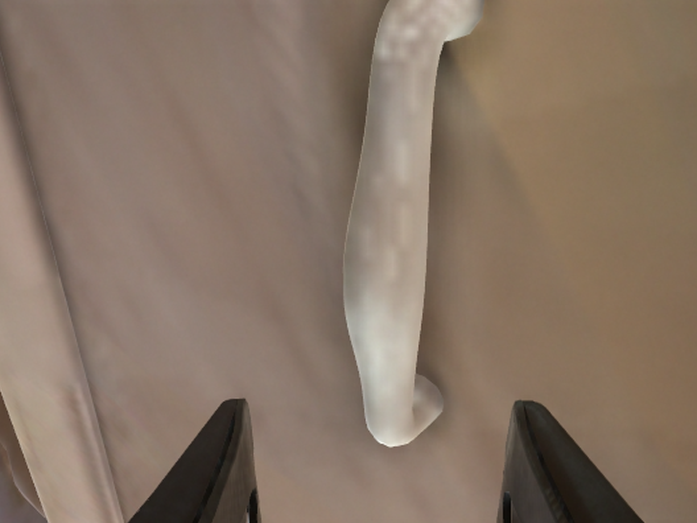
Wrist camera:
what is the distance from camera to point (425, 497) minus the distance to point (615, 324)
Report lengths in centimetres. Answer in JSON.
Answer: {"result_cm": 5.8}
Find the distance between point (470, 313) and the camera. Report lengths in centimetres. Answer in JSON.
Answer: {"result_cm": 16.4}
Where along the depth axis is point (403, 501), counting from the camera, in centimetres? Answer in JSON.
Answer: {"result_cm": 21.0}
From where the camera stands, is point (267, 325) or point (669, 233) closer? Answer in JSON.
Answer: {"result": "point (669, 233)"}
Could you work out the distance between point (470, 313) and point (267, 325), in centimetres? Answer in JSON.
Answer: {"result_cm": 5.9}
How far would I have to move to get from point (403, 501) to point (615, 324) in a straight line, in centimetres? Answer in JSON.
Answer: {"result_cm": 8.9}
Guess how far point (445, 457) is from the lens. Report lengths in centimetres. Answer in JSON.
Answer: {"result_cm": 19.2}
